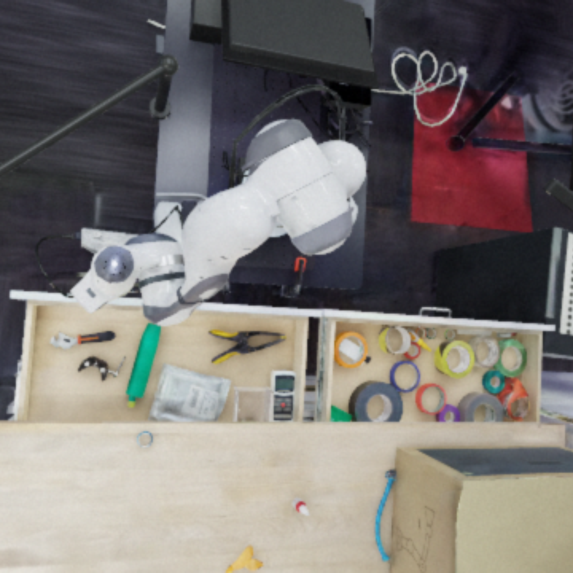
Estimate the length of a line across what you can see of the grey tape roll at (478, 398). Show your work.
Actual size ≈ 14.3 cm
Opposite edges: (457, 406), (502, 406)
Size in pixels = 502 - 457 = 45 px
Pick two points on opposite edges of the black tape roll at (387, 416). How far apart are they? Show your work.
Actual size ≈ 16.0 cm
Opposite edges: (348, 401), (402, 401)
Size in pixels = 402 - 348 = 54 px
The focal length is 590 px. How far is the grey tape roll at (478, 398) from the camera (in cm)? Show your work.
Depth = focal length × actual size / size in pixels = 590 × 14.3 / 45 = 187.5 cm
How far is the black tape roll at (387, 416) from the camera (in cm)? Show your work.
Depth = focal length × actual size / size in pixels = 590 × 16.0 / 54 = 174.8 cm
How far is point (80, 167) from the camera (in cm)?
221.1
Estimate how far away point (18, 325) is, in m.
2.126
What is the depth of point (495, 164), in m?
2.770
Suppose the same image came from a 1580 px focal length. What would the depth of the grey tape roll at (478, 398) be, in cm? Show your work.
Depth = focal length × actual size / size in pixels = 1580 × 14.3 / 45 = 502.1 cm
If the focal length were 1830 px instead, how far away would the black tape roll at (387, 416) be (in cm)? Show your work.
Depth = focal length × actual size / size in pixels = 1830 × 16.0 / 54 = 542.2 cm
